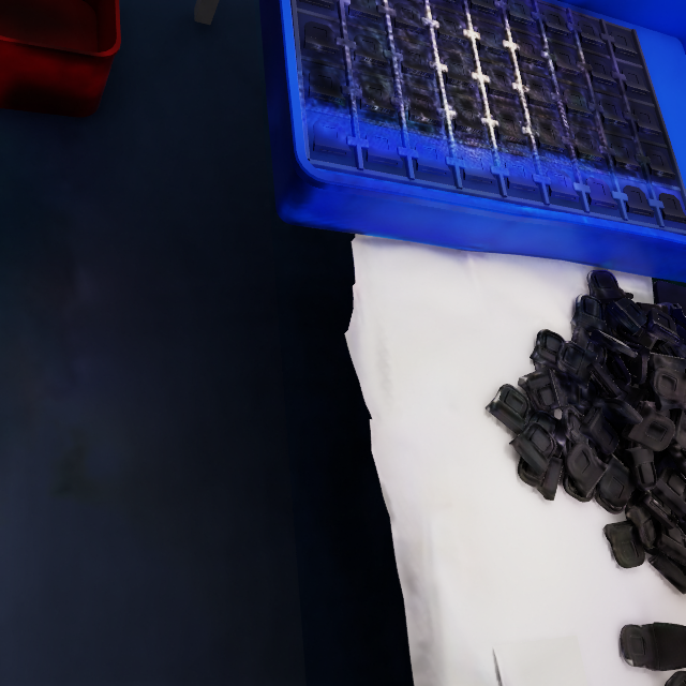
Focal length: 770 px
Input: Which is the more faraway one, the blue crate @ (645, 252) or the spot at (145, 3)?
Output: the spot at (145, 3)
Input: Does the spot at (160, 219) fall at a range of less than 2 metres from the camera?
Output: yes
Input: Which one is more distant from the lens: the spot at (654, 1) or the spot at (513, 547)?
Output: the spot at (654, 1)
